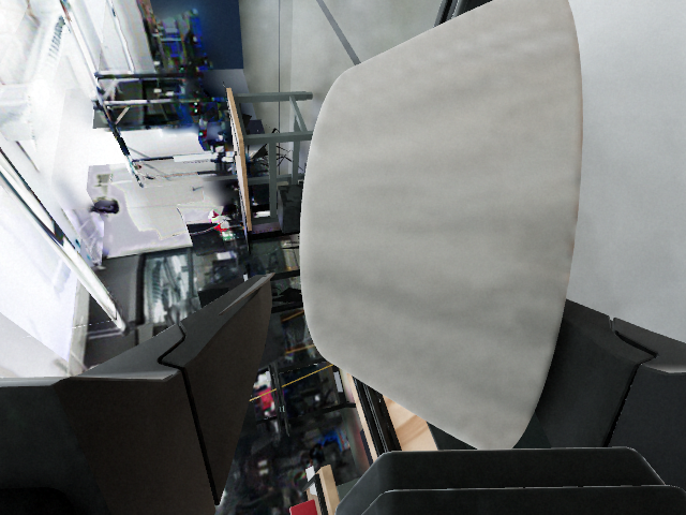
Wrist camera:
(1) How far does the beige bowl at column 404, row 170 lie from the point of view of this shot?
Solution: 3.5 inches from the camera.
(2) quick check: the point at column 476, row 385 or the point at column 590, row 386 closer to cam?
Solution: That's the point at column 590, row 386.
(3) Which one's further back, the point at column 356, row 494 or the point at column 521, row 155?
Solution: That's the point at column 521, row 155.
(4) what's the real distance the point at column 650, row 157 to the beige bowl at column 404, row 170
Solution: 4.3 inches or so.
